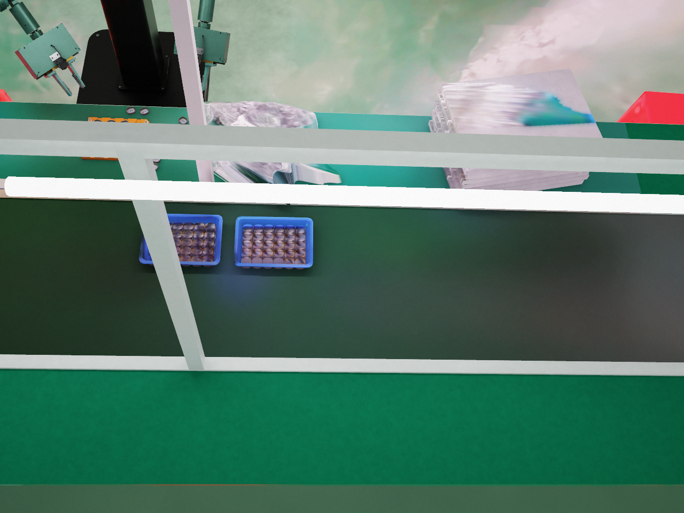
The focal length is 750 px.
### need distance point (157, 101) to the upright post at (190, 56)
Measure in metres. Tell me briefly.
Just about 1.17 m.

### I need the depth offset of point (157, 101) relative to the blue tray at (294, 223), please. Measure in metres. Tell me briefly.
Looks like 0.58 m.

### From this vantage point, how far off is the upright post at (190, 56), in metres? Tell me briefly.
The camera is 1.72 m from the upright post at (190, 56).

### Depth of point (503, 104) from the viewer, in metres? Tell me briefly.
Roughly 2.25 m.

### How far is point (222, 114) from me, looking through this camera, in metres? Tell me briefly.
The depth is 2.38 m.

